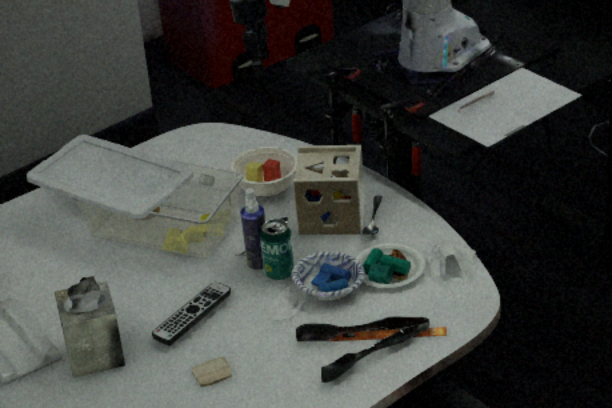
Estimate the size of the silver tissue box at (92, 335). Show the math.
Physical span ≈ 18.3 cm
Edge pixels: (80, 281), (100, 371)
Span in pixels = √((100 − 80)² + (371 − 281)²) = 92 px
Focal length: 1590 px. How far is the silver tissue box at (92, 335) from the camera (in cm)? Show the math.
Distance from the camera = focal length × physical span / span in pixels = 1590 × 18.3 / 92 = 316.3 cm
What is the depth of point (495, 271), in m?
4.546
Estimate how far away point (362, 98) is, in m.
3.645
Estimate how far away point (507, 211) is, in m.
4.786
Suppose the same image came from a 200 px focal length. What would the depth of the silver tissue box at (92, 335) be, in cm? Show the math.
Distance from the camera = focal length × physical span / span in pixels = 200 × 18.3 / 92 = 39.8 cm
